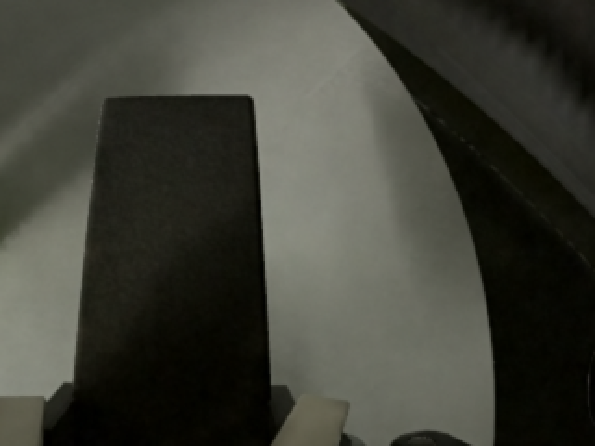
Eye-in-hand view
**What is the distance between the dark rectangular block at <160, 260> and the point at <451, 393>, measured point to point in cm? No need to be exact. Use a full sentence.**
The direct distance between the dark rectangular block at <160, 260> and the point at <451, 393> works out to 17 cm.

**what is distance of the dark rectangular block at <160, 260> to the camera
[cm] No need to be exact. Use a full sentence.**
Looking through the camera, the dark rectangular block at <160, 260> is about 14 cm away.

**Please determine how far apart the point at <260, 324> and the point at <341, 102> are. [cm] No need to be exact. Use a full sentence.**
The Euclidean distance from the point at <260, 324> to the point at <341, 102> measures 20 cm.

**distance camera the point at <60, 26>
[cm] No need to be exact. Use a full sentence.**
In camera coordinates, the point at <60, 26> has a depth of 30 cm.

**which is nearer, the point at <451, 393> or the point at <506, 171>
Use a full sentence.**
The nearer to the camera, of the point at <451, 393> and the point at <506, 171>, is the point at <451, 393>.

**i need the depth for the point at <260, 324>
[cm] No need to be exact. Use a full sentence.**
The point at <260, 324> has a depth from the camera of 13 cm.

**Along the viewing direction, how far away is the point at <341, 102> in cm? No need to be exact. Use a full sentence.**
The depth at the point at <341, 102> is 31 cm.

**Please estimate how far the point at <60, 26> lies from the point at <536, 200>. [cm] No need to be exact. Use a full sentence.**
A string stretched from the point at <60, 26> to the point at <536, 200> would measure 166 cm.

